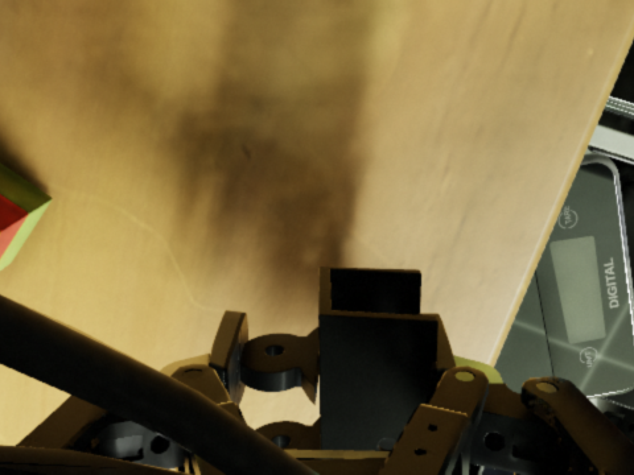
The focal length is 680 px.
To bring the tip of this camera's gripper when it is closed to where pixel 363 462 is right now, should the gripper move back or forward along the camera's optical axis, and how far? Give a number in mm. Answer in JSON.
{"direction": "back", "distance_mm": 78}

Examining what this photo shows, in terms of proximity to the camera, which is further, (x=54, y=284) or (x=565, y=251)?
(x=565, y=251)

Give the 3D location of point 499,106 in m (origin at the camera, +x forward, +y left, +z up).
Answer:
(0.234, -0.063, 0.045)

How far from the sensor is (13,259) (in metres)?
0.259

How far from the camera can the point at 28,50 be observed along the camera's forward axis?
0.771ft

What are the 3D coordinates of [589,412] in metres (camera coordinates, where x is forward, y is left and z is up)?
(0.150, -0.061, -0.039)

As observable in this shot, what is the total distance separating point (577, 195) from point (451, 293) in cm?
13.5

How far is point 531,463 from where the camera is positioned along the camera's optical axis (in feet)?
0.529

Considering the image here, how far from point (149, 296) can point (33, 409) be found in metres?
0.071

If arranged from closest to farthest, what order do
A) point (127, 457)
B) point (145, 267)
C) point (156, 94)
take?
point (127, 457) → point (156, 94) → point (145, 267)

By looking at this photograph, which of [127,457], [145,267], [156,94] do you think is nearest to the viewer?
[127,457]

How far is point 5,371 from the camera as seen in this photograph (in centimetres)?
27.5

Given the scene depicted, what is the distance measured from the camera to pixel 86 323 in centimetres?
26.7

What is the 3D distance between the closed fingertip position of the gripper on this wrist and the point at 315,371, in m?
0.028

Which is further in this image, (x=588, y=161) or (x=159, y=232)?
(x=588, y=161)

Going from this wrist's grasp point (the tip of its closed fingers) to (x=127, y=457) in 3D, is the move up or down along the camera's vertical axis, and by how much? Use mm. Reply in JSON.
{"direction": "down", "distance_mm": 21}

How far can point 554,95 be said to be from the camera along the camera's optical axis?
0.761ft

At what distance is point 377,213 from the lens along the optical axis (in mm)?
248

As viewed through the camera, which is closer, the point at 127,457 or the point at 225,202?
the point at 127,457

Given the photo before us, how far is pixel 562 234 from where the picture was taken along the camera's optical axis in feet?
1.180

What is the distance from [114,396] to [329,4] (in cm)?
18.9

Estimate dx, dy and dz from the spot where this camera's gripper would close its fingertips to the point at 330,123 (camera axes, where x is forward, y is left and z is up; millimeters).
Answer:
(20, 1, 71)

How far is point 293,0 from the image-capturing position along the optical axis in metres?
0.226

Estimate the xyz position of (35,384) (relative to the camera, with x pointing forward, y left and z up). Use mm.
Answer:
(276, 111, -58)

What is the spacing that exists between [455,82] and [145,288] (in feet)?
0.445

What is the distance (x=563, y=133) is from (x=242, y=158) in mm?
113

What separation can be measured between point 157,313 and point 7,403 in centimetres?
7.4
